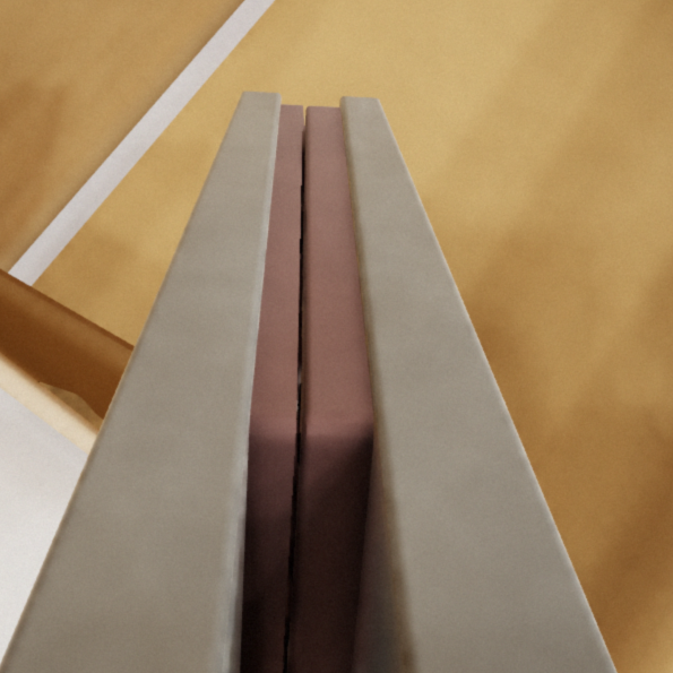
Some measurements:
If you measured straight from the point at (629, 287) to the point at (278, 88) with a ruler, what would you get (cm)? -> approximately 6.7 centimeters
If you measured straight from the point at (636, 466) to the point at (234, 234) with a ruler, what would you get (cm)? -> approximately 11.9 centimeters
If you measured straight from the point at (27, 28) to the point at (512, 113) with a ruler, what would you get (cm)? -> approximately 8.6 centimeters
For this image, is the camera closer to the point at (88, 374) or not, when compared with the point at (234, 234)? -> no
